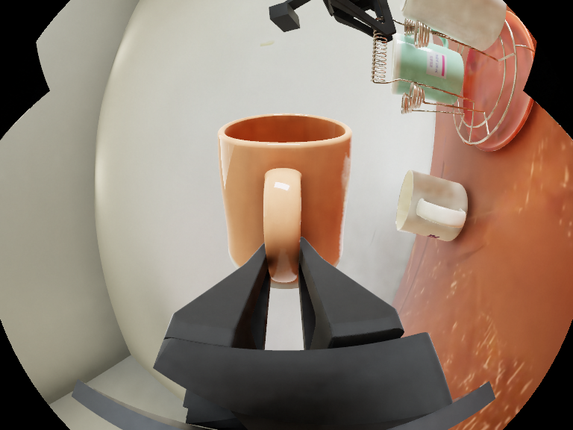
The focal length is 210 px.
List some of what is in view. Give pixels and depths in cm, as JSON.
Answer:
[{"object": "white mug", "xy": [448, 213], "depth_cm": 18.0}, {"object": "wire mug rack", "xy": [495, 101], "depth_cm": 13.1}, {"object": "peach mug", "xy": [268, 164], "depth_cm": 9.4}]

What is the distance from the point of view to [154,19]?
0.672 meters

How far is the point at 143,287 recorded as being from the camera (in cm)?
94.8

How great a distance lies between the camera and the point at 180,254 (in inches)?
29.61

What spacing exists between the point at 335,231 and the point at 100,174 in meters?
1.602

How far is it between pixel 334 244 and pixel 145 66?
123.2 centimetres

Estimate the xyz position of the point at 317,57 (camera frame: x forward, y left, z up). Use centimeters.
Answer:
(45.1, -8.3, 42.5)

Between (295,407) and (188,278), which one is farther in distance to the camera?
(188,278)

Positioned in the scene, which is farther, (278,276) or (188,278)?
(188,278)

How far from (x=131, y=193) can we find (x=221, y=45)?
79.2cm

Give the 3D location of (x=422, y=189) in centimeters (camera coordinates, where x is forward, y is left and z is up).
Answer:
(22.4, -17.1, 3.2)

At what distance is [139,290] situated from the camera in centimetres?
98.4

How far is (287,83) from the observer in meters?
0.495

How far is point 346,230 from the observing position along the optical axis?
50.3 cm

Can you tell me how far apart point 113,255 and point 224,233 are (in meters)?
1.092

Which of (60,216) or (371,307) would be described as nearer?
(371,307)

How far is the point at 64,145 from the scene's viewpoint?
0.789m

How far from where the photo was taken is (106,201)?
3.308ft
